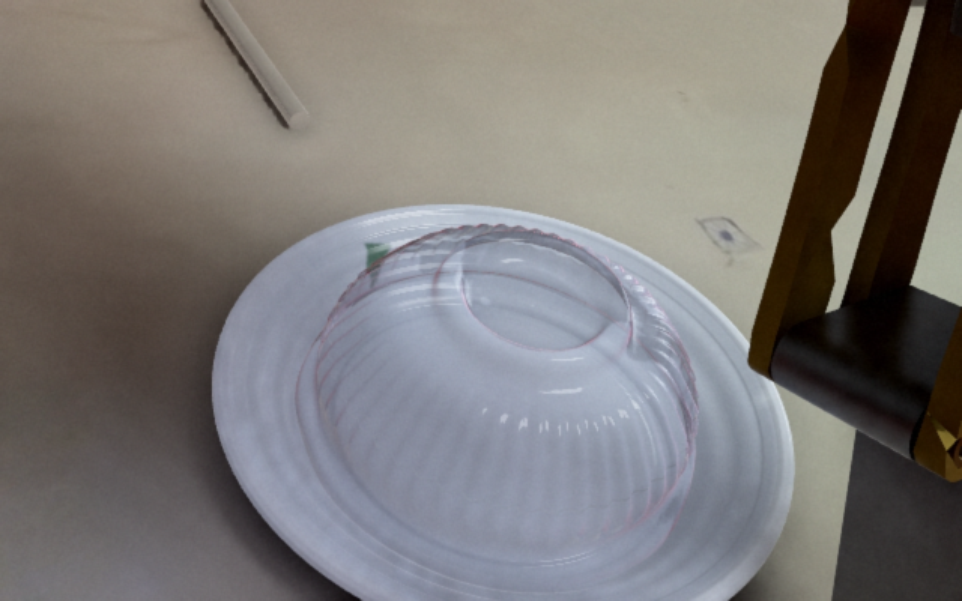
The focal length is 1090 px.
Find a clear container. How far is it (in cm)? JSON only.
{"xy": [432, 383], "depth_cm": 21.5}
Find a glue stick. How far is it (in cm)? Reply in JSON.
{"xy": [275, 90], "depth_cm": 33.4}
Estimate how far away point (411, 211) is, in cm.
28.8
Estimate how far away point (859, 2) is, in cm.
13.2
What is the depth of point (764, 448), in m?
0.25
